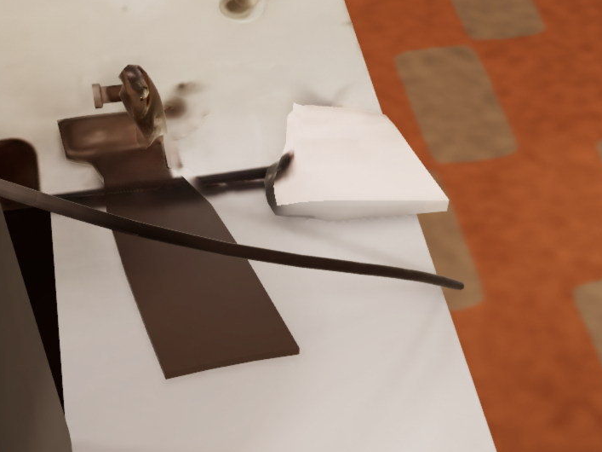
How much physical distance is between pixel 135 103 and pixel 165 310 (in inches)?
4.03

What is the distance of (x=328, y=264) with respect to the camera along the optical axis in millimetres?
388

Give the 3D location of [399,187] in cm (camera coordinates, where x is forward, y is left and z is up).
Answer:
(49.7, -4.6, 1.8)

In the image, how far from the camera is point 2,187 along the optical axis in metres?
0.292

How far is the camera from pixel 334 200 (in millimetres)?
491

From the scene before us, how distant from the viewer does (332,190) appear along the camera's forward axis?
1.608 feet

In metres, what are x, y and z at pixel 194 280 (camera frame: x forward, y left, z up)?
(0.474, 0.047, -0.024)

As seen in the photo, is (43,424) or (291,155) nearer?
(43,424)

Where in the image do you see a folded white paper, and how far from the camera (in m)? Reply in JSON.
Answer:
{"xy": [380, 173], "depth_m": 0.495}

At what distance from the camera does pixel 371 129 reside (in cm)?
50.0

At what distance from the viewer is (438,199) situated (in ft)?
1.645

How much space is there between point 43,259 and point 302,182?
121mm

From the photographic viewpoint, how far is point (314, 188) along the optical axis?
19.26 inches

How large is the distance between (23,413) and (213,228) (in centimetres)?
20.0

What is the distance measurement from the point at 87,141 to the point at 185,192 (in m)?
0.058

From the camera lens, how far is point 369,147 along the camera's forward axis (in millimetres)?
496

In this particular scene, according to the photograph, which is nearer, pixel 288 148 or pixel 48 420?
pixel 48 420

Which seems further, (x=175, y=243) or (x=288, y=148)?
(x=288, y=148)
